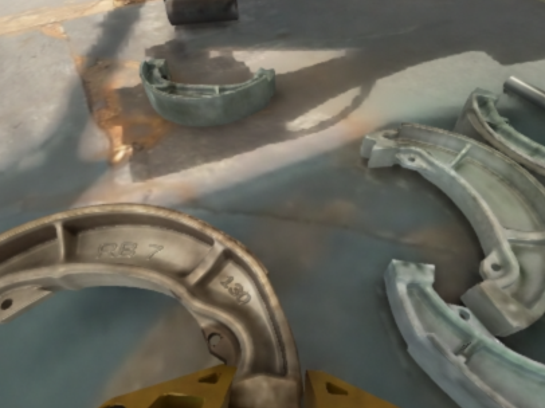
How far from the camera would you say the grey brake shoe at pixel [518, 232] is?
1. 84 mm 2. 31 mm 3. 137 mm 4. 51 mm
3
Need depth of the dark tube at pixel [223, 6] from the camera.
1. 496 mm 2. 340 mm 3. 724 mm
2
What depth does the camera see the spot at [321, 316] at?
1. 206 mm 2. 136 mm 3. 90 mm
2
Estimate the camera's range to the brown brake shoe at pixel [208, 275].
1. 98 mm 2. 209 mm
1
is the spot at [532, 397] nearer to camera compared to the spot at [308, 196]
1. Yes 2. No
1
